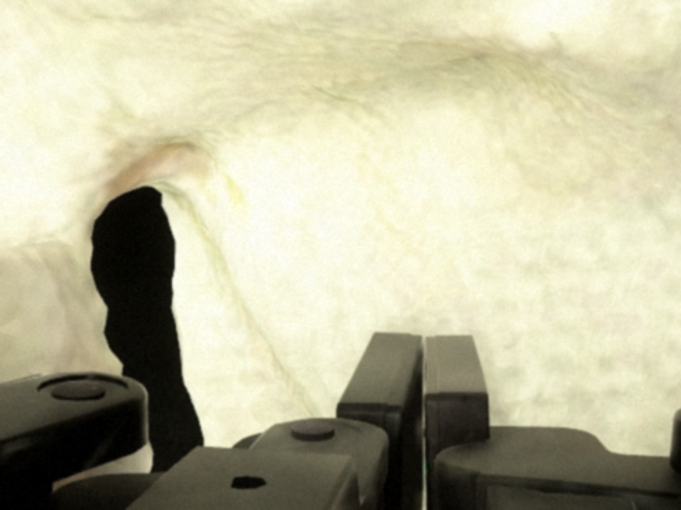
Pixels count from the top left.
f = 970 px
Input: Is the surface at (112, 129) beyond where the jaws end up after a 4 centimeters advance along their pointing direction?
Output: No.
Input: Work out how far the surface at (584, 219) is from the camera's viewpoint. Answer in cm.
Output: 16.3 centimeters.
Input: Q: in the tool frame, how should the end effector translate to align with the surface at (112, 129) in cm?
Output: 4.8 centimeters left, 3.7 centimeters up.
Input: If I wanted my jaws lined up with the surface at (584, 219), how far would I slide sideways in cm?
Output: 2.6 centimeters right.
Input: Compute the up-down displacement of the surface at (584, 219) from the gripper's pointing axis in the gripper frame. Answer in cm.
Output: 2.2 centimeters up.
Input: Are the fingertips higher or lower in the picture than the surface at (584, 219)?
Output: Lower.
